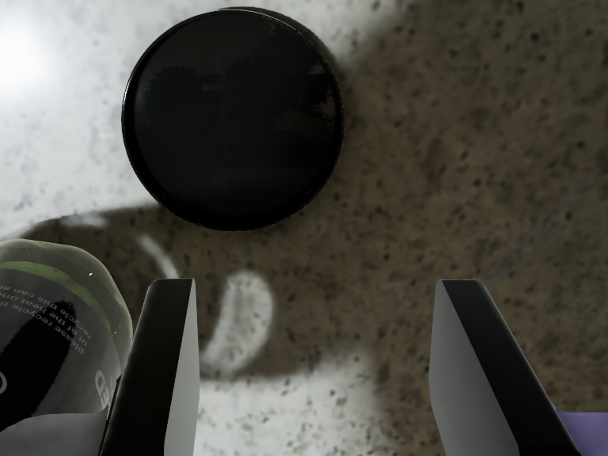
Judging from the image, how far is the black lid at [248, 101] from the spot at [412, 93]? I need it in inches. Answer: 2.3 inches.
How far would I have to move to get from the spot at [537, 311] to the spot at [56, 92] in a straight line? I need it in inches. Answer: 7.9 inches.
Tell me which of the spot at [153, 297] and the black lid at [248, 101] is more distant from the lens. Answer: The black lid at [248, 101].
